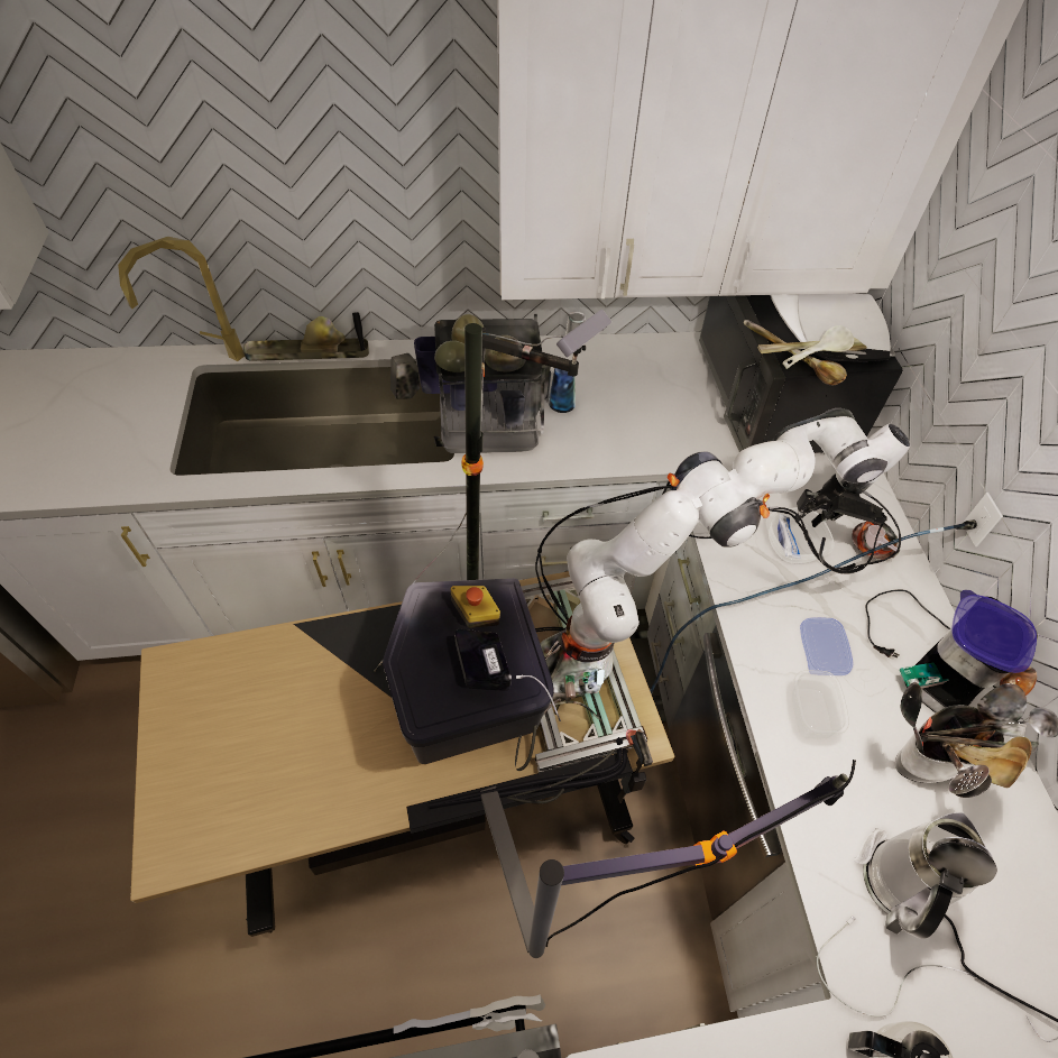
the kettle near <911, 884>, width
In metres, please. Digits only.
0.15
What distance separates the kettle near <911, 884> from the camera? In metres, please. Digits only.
1.36
